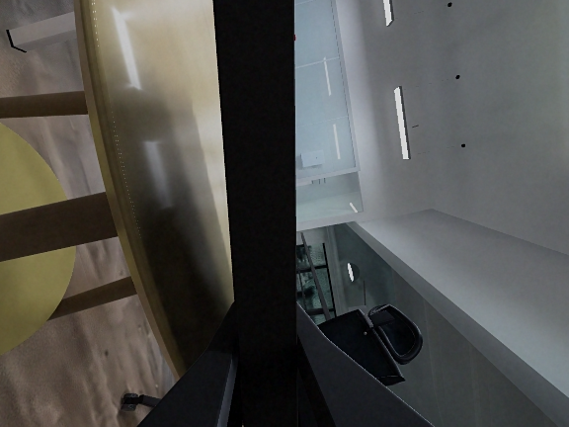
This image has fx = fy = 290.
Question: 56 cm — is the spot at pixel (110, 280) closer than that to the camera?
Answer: no

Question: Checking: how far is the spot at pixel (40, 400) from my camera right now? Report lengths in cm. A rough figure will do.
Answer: 75 cm

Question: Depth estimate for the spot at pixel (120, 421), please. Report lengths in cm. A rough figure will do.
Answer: 105 cm

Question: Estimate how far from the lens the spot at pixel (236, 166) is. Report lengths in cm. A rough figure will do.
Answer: 6 cm

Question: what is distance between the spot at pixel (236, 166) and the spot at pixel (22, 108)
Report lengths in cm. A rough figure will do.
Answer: 63 cm

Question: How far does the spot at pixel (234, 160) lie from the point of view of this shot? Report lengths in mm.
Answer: 60 mm

